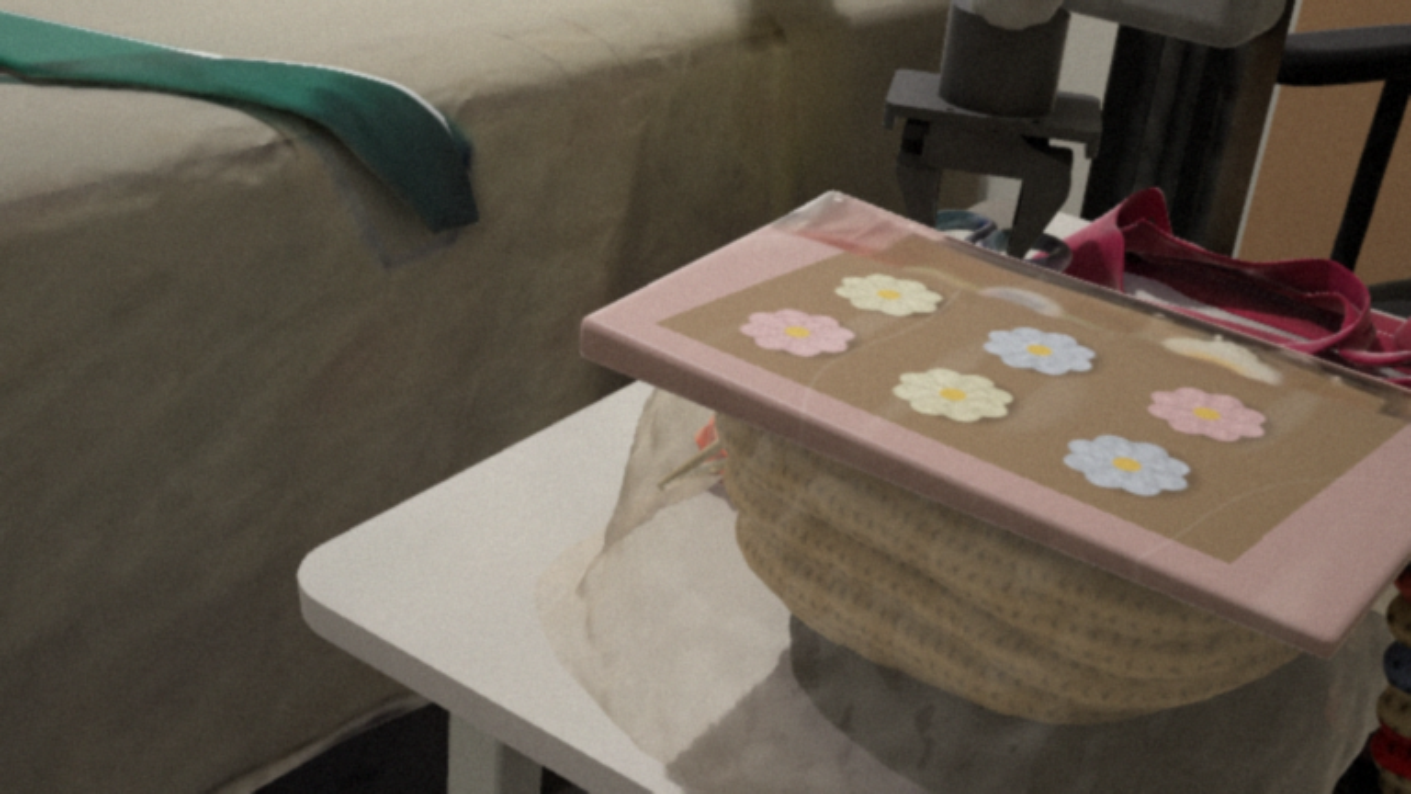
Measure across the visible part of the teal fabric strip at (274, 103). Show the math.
True span ≈ 27.5 cm
Endpoints: (64, 22), (470, 180)
Apparent span = √((470 - 64)² + (180 - 22)²) = 436 px
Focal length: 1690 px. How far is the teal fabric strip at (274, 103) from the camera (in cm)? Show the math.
Depth = focal length × true span / apparent span = 1690 × 27.5 / 436 = 106.6 cm
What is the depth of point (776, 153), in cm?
138.5
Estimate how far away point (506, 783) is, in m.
0.677
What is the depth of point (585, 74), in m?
1.191
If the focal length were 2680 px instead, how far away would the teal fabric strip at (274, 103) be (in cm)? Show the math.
Depth = focal length × true span / apparent span = 2680 × 27.5 / 436 = 169.0 cm
